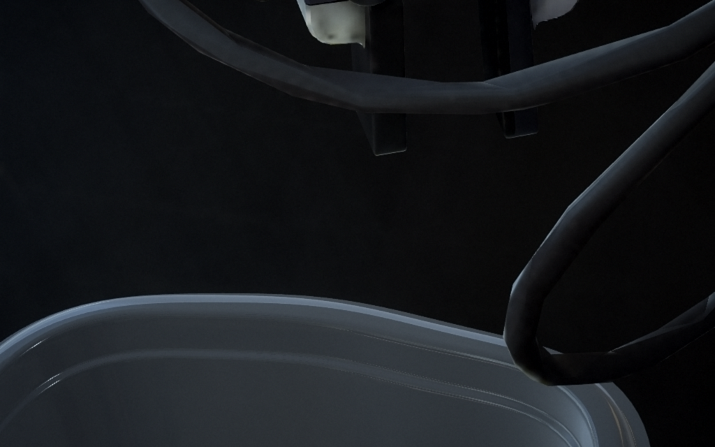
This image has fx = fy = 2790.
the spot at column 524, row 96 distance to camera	0.332 m
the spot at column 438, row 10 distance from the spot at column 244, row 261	0.123 m
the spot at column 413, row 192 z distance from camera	0.774 m
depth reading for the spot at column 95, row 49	0.832 m
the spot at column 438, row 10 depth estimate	0.837 m
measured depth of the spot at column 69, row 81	0.821 m
